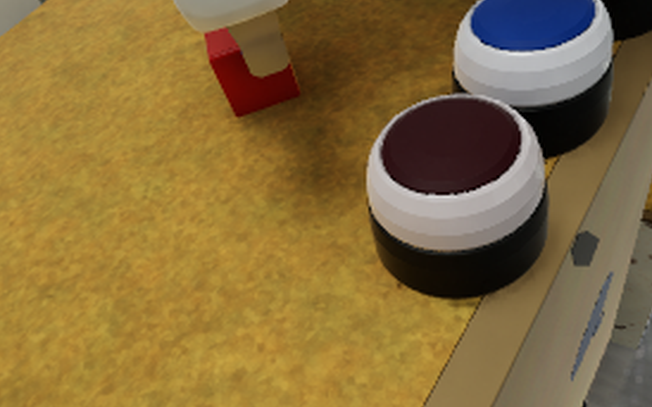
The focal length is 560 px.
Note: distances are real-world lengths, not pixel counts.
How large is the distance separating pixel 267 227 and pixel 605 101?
14.5cm

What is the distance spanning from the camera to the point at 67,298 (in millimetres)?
247

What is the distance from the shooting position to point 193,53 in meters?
0.359

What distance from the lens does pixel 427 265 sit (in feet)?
0.609

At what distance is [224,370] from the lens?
202mm

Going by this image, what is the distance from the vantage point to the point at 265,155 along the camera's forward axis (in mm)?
277

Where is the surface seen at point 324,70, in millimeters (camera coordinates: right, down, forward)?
(0, -68, 312)

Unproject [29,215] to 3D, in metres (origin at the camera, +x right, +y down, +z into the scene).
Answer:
(-0.148, 0.008, 0.293)

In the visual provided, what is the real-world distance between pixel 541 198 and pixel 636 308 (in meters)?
0.405

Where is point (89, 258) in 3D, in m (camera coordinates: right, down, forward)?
(-0.107, 0.027, 0.260)

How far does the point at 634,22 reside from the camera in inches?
10.24

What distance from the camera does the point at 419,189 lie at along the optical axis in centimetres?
17.4

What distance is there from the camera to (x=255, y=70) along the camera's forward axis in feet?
0.828

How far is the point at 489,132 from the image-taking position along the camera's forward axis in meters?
0.181

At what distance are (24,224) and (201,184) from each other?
9.3 centimetres
